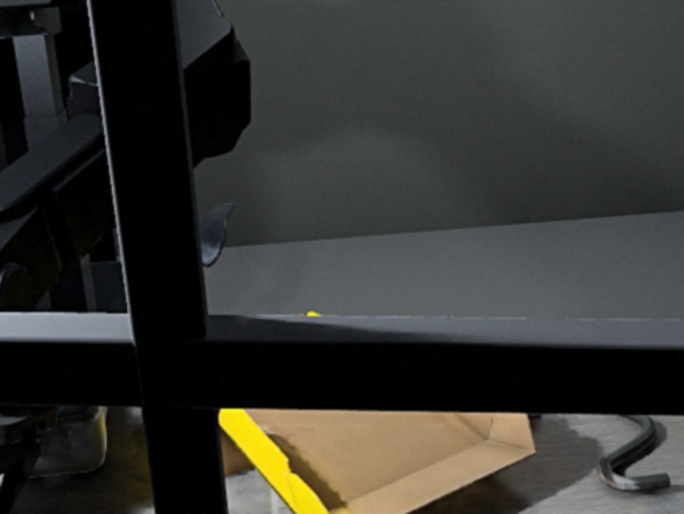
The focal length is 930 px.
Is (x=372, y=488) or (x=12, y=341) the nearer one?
(x=12, y=341)

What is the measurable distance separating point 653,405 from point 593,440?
0.447 m

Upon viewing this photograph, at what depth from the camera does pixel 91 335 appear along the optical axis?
31.3 centimetres

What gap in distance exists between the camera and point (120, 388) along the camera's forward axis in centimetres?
31.6

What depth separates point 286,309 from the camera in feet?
8.349

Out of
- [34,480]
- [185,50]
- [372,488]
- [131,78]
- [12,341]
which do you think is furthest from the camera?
[185,50]

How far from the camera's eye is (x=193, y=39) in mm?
797

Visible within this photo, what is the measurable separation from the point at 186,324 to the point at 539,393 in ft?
0.394

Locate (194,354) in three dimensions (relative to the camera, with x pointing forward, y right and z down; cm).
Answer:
(31.2, -5.0, 3.3)

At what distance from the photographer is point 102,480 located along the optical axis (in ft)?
2.346

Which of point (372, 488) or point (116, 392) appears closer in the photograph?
point (116, 392)

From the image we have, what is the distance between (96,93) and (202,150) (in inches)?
4.44

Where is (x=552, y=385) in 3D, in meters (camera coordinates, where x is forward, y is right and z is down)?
(0.315, 0.070, 0.043)

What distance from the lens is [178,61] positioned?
289mm

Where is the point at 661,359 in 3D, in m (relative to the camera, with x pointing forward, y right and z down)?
(0.312, 0.105, 0.034)

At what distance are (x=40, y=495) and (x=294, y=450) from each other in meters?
0.201

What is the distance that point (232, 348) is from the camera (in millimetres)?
311

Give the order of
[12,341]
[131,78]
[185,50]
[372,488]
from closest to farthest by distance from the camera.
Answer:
[131,78] < [12,341] < [372,488] < [185,50]

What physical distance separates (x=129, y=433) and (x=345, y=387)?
1.687 ft

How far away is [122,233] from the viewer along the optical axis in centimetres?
29.8

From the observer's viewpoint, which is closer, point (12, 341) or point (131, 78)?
point (131, 78)

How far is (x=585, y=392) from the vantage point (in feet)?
1.036

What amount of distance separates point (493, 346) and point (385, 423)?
0.412 metres
